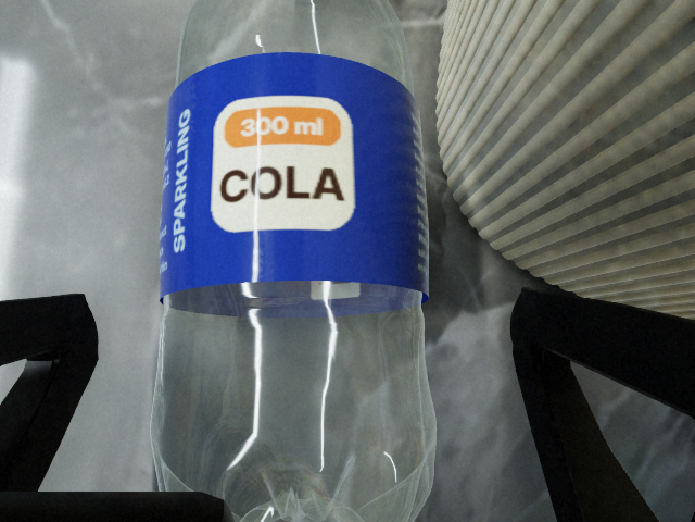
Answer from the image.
The camera depth at pixel [436, 34] is 163 millimeters.
The camera depth at pixel [451, 206] is 152 millimeters.
The camera depth at pixel [551, 243] is 122 millimeters.
The camera depth at pixel [633, 516] is 79 millimeters.
The camera depth at pixel [133, 372] is 131 millimeters.
